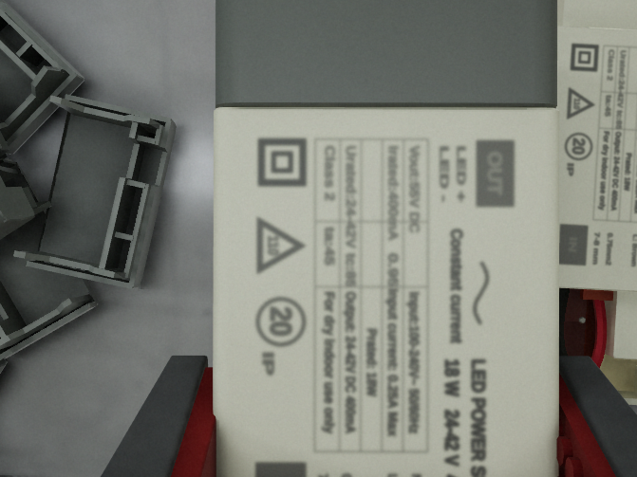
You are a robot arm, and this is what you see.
In camera coordinates, the gray clip-on cover at pixel x=112, y=157 has a depth of 18.5 cm.
In camera coordinates, the spot at pixel x=384, y=113 has a depth of 8.8 cm.
In camera coordinates, the spot at pixel x=29, y=194 has a depth of 16.7 cm.
In camera coordinates, the spot at pixel x=89, y=167 has a depth of 18.5 cm.
In camera coordinates, the spot at pixel x=170, y=401 has a depth of 9.0 cm.
In camera coordinates, the spot at pixel x=370, y=274 has a depth of 8.8 cm.
